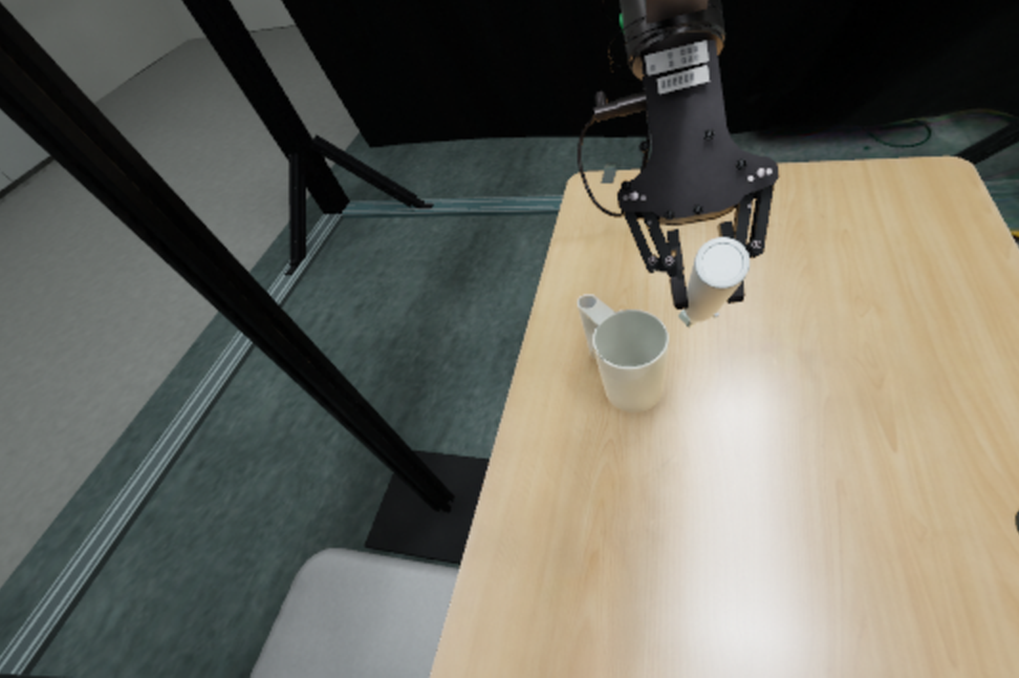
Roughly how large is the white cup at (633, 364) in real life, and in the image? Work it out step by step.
Physical span ≈ 11.2 cm
Opposite edges: (620, 311), (646, 410)
Span in the image = sqrt((646 - 620)^2 + (410 - 311)^2) = 102 px
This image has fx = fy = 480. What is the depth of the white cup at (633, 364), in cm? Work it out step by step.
Depth = focal length * physical span / span in the image = 480 * 11.2 / 102 = 52.7 cm
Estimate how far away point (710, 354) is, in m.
0.57
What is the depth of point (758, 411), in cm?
51.4
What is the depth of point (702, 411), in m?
0.53
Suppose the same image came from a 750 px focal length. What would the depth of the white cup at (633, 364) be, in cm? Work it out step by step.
Depth = focal length * physical span / span in the image = 750 * 11.2 / 102 = 82.4 cm
